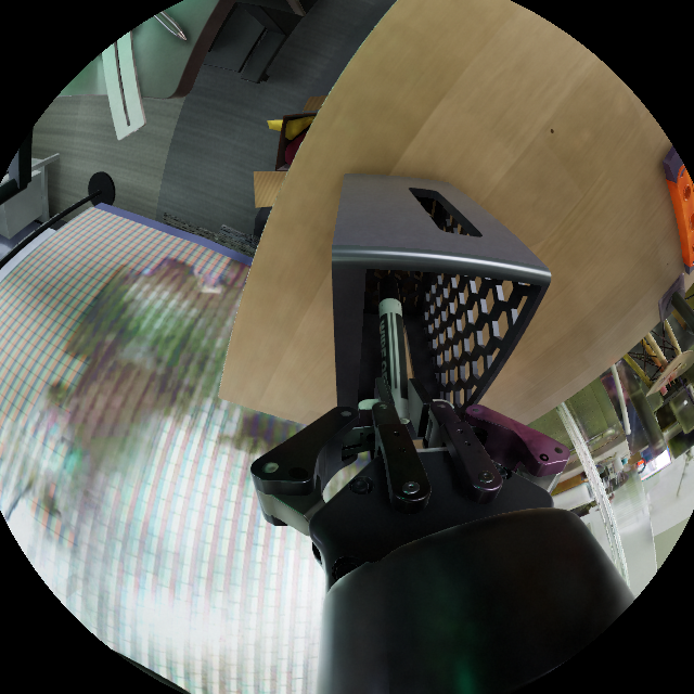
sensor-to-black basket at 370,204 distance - 106mm
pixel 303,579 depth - 431mm
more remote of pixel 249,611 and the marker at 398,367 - Pixel 249,611
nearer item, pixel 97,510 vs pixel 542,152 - Pixel 542,152
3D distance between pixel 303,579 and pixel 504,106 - 802mm
